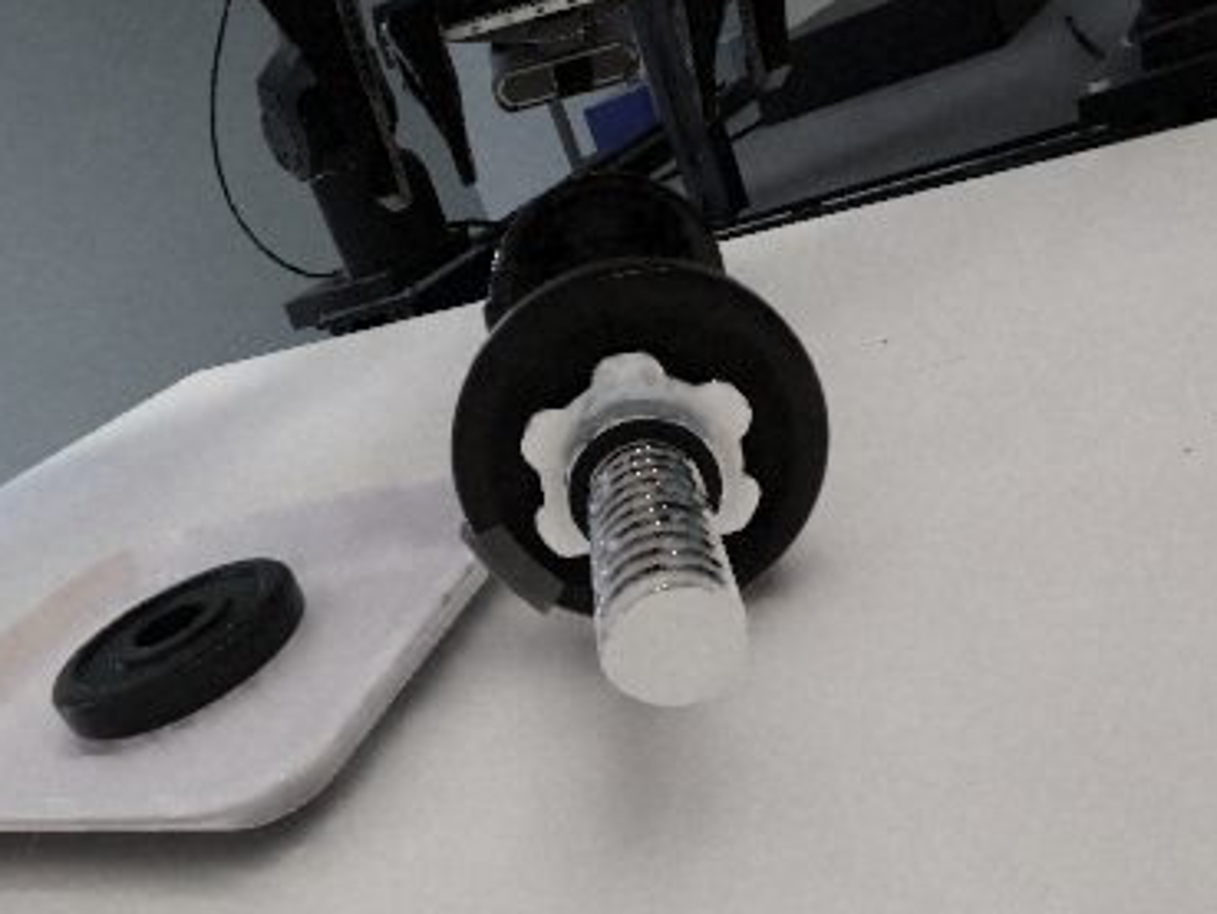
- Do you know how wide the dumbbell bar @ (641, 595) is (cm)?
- 2.4 cm
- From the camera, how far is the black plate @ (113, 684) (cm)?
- 37.6 cm
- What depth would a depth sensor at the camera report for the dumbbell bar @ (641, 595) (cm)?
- 18.9 cm
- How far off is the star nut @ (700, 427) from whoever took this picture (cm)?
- 25.7 cm
